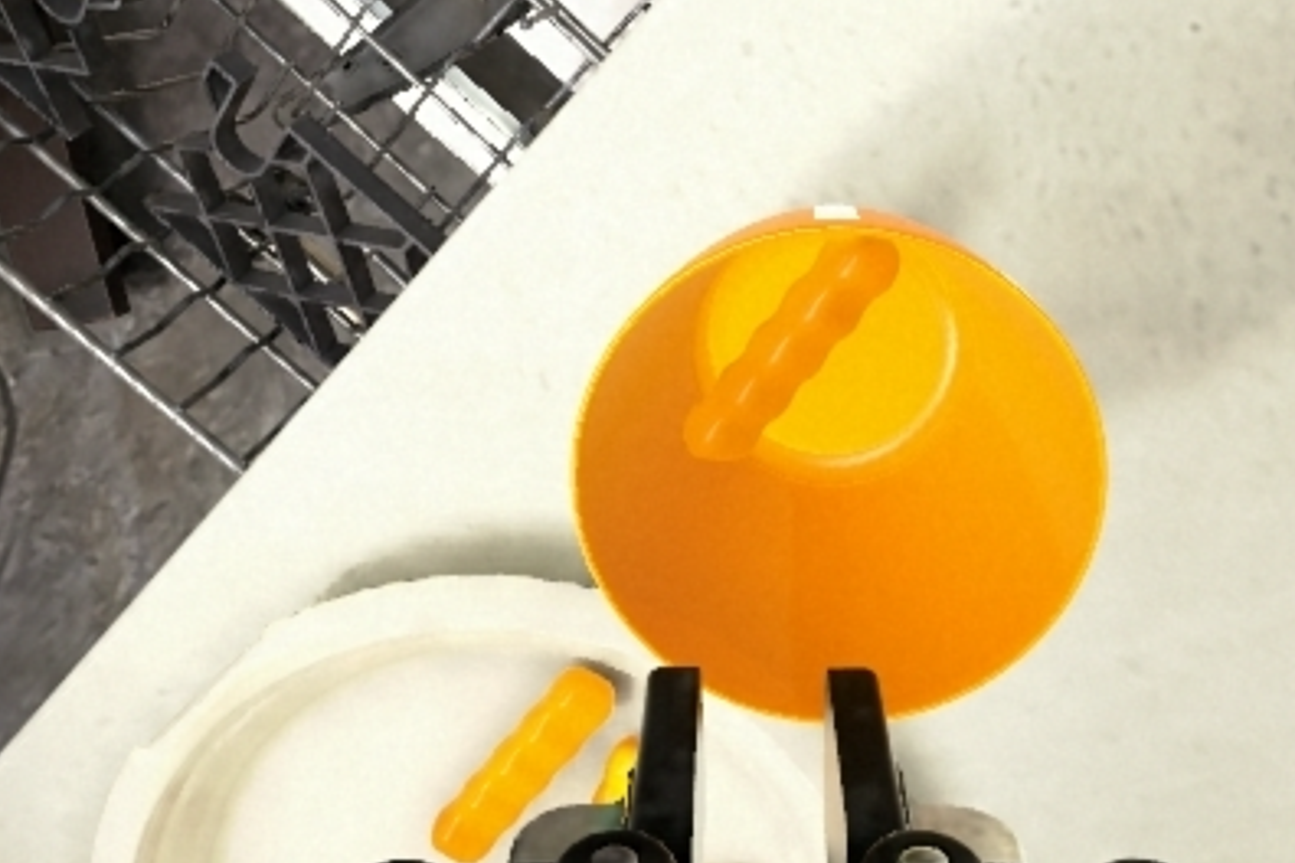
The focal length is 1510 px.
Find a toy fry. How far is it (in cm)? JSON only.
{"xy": [560, 733], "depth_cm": 30.8}
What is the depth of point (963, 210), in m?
0.29
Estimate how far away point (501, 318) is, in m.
0.30
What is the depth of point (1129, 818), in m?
0.32
